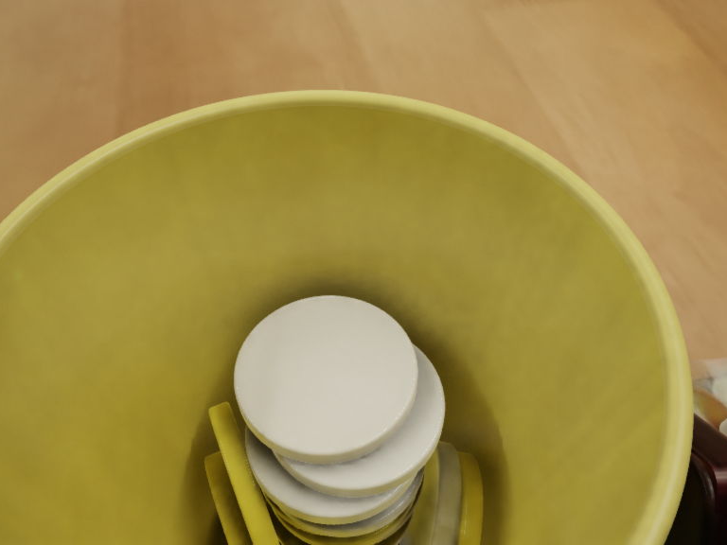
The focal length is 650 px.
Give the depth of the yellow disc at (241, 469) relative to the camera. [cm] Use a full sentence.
The yellow disc at (241, 469) has a depth from the camera of 9.9cm.
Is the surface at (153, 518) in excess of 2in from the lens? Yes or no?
yes
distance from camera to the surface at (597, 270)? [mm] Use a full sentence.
Relative to the camera, the surface at (597, 270) sits at a depth of 78mm.
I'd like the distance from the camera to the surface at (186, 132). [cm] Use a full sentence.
Looking through the camera, the surface at (186, 132) is about 8.9cm away.
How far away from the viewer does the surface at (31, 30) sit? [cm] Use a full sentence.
The estimated depth of the surface at (31, 30) from the camera is 27.6cm.
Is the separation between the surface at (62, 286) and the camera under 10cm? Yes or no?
yes
